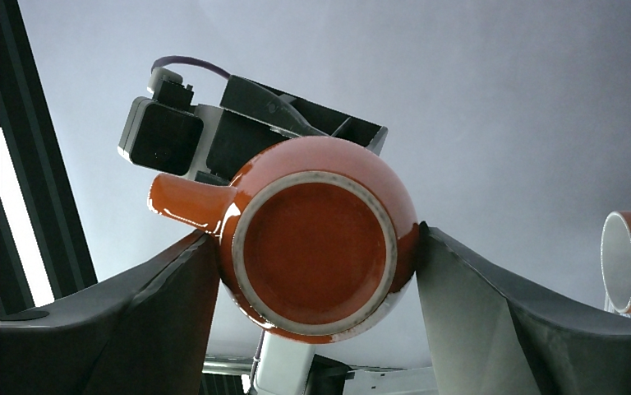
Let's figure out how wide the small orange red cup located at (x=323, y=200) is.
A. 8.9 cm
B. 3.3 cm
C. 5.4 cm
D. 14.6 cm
C
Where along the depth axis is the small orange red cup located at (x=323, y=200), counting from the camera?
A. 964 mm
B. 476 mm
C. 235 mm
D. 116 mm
D
